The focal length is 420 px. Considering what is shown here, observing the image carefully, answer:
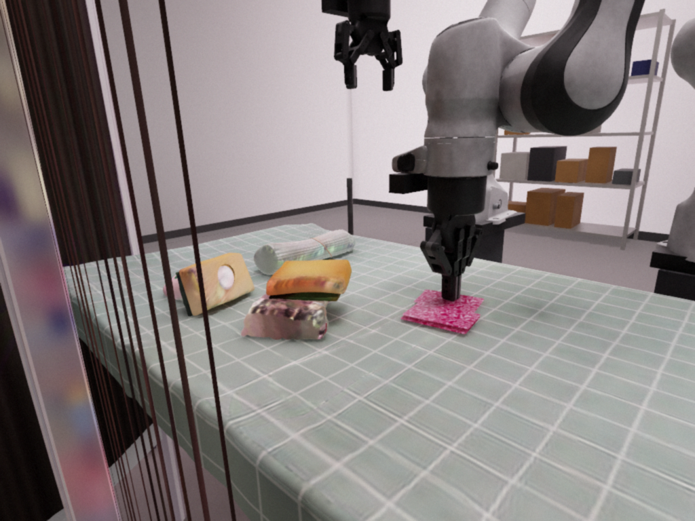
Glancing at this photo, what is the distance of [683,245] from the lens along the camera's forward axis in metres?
0.693

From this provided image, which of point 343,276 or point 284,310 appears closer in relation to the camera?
point 284,310

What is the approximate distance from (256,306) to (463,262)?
11.23 inches

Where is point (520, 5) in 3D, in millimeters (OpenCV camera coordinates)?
(393, -579, 949)

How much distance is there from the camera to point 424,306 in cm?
56.6

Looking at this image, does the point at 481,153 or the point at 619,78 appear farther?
the point at 481,153

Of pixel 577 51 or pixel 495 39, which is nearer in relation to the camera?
pixel 577 51

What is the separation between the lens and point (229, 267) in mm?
601

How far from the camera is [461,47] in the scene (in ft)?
1.538

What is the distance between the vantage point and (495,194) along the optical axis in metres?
1.010

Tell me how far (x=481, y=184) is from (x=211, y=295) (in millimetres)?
380

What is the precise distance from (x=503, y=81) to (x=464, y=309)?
0.287 meters

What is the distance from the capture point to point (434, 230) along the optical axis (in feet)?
1.779

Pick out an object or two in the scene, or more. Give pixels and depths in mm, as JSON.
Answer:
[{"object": "sponge", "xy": [241, 284], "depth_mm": 620}, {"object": "shiny packet", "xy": [280, 321], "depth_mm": 490}, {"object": "playing card", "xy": [436, 316], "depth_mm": 532}]

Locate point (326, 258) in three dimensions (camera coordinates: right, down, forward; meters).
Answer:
(-0.042, -0.005, 0.813)

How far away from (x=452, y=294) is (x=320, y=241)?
296 millimetres

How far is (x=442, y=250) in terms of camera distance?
53.3 cm

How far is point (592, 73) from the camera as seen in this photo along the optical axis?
401 mm
